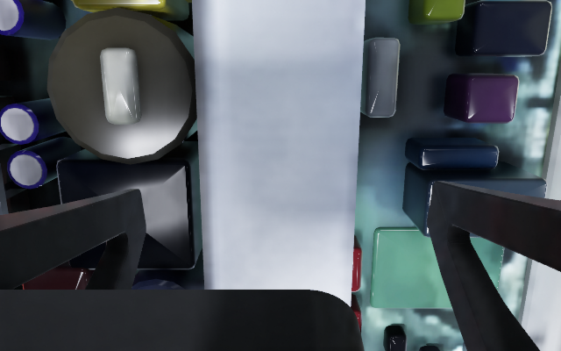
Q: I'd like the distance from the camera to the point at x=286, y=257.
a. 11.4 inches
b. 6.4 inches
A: b
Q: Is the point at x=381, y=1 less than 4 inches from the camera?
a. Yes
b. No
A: b
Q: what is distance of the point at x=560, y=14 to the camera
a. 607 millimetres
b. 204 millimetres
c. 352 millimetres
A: b
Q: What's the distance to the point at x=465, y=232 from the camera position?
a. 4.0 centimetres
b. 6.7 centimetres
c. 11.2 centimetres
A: c
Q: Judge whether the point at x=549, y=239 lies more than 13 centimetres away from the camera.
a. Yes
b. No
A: b
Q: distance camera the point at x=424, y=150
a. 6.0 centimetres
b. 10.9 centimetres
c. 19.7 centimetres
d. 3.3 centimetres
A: c
